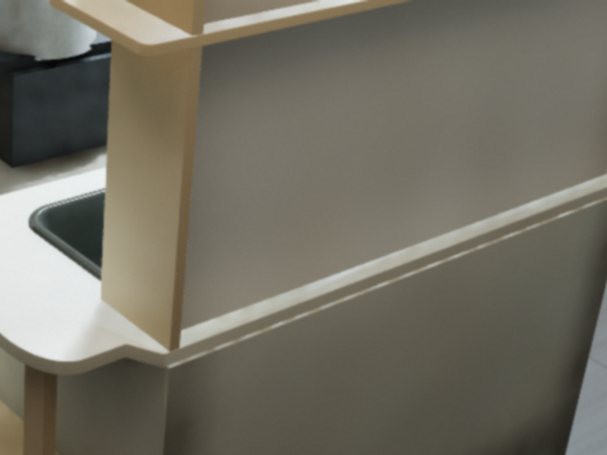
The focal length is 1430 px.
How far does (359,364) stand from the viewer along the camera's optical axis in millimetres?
1296

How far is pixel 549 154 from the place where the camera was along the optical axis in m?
1.41

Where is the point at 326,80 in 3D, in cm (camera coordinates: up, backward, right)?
(11.8, -114.0, 1.9)

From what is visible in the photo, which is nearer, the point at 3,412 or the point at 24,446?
the point at 24,446

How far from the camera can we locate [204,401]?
1165 mm

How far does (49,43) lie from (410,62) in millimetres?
546

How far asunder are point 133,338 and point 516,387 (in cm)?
53.3

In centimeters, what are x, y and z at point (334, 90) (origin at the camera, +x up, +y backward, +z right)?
(11.1, -115.1, 2.5)

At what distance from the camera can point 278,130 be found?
3.698 ft

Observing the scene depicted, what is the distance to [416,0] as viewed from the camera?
1.17m

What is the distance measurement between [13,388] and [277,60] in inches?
17.37

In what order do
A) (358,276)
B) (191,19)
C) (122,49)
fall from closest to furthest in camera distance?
(191,19) < (122,49) < (358,276)

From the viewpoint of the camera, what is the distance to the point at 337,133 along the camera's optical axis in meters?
1.18

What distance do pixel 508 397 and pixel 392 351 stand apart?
240 mm

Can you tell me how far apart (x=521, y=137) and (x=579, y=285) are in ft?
0.75

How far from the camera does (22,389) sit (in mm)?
1314

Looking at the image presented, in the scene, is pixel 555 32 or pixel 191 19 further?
pixel 555 32

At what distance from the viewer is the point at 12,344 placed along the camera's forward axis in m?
1.11

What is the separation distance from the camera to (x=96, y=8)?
3.355ft

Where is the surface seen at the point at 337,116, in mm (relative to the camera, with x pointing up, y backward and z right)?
(90, -1167, 27)

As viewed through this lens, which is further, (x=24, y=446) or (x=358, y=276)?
(x=358, y=276)

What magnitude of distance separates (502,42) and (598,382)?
101.8 cm

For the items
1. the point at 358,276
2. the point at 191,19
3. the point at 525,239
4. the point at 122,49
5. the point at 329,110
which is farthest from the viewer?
the point at 525,239
